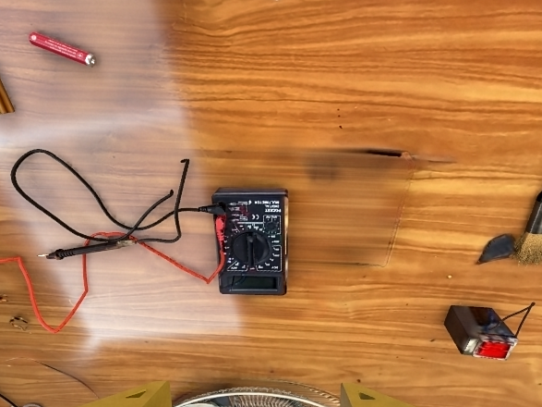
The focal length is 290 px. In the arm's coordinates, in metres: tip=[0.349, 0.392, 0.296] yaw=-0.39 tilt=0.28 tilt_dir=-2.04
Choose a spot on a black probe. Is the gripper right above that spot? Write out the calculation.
Black probe: at (96, 247)
Where the gripper would land: (279, 188)
Offset right in the picture: about -0.205 m
Offset up in the picture: about -0.074 m
Picture right, in the arm's axes = (cos(yaw), sin(yaw)) = (cos(-0.39), sin(-0.39)) = (0.925, -0.380)
Picture up, in the arm's axes = (-sin(yaw), cos(yaw)) = (0.380, 0.925)
Move = offset right * picture right + offset up * picture up = -0.205 * (0.925, -0.380) + (-0.074) * (0.380, 0.925) = (-0.218, 0.009) m
Goal = tip + move = (0.349, 0.392) + (-0.218, 0.009) = (0.131, 0.401) m
Length of the move = sqrt((-0.218)^2 + 0.009^2) = 0.218 m
Lined up (within 0.02 m)? 0.218 >= 0.02, so no
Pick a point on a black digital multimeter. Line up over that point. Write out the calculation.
Black digital multimeter: at (248, 233)
Where the gripper would land: (279, 188)
Offset right in the picture: about -0.032 m
Offset up in the picture: about -0.044 m
Picture right, in the arm's axes = (cos(yaw), sin(yaw)) = (cos(-0.39), sin(-0.39)) = (0.925, -0.380)
Picture up, in the arm's axes = (-sin(yaw), cos(yaw)) = (0.380, 0.925)
Move = offset right * picture right + offset up * picture up = -0.032 * (0.925, -0.380) + (-0.044) * (0.380, 0.925) = (-0.046, -0.029) m
Goal = tip + move = (0.349, 0.392) + (-0.046, -0.029) = (0.303, 0.363) m
Length of the move = sqrt((-0.046)^2 + (-0.029)^2) = 0.054 m
Lined up before moving (within 0.02 m)? 0.054 >= 0.02, so no
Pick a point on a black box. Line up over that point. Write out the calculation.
Black box: at (469, 335)
Where the gripper would land: (279, 188)
Offset right in the picture: about 0.208 m
Offset up in the picture: about -0.159 m
Picture right, in the arm's axes = (cos(yaw), sin(yaw)) = (cos(-0.39), sin(-0.39)) = (0.925, -0.380)
Picture up, in the arm's axes = (-sin(yaw), cos(yaw)) = (0.380, 0.925)
Move = offset right * picture right + offset up * picture up = 0.208 * (0.925, -0.380) + (-0.159) * (0.380, 0.925) = (0.132, -0.226) m
Goal = tip + move = (0.349, 0.392) + (0.132, -0.226) = (0.481, 0.166) m
Length of the move = sqrt(0.132^2 + (-0.226)^2) = 0.262 m
Lined up before moving (within 0.02 m)? 0.262 >= 0.02, so no
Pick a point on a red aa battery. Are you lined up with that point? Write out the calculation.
Red aa battery: at (42, 43)
Where the gripper would land: (279, 188)
Offset right in the picture: about -0.197 m
Offset up in the picture: about 0.129 m
Picture right, in the arm's axes = (cos(yaw), sin(yaw)) = (cos(-0.39), sin(-0.39)) = (0.925, -0.380)
Picture up, in the arm's axes = (-sin(yaw), cos(yaw)) = (0.380, 0.925)
Move = offset right * picture right + offset up * picture up = -0.197 * (0.925, -0.380) + 0.129 * (0.380, 0.925) = (-0.133, 0.194) m
Goal = tip + move = (0.349, 0.392) + (-0.133, 0.194) = (0.216, 0.586) m
Length of the move = sqrt((-0.133)^2 + 0.194^2) = 0.235 m
Lined up (within 0.02 m)? 0.235 >= 0.02, so no
